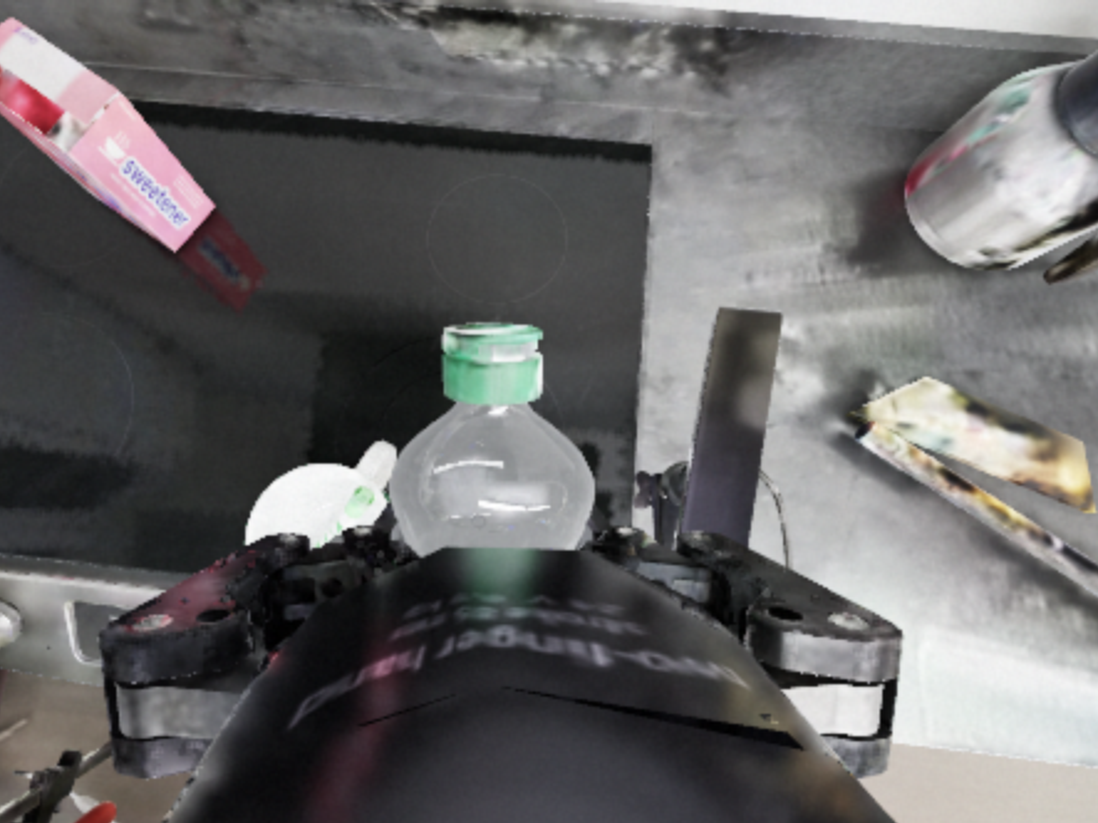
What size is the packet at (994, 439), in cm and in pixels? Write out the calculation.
Actual span ≈ 20.8 cm
Edge pixels: (885, 395), (1090, 478)
Span in the image = √((1090 - 885)² + (478 - 395)²) = 221 px
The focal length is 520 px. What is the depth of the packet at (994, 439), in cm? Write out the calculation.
Depth = focal length · actual span / span in the image = 520 · 20.8 / 221 = 48.9 cm
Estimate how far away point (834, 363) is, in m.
0.544
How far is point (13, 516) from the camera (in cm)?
51.7
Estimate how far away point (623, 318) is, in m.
0.547
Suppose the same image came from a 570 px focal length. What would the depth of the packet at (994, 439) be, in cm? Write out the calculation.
Depth = focal length · actual span / span in the image = 570 · 20.8 / 221 = 53.6 cm
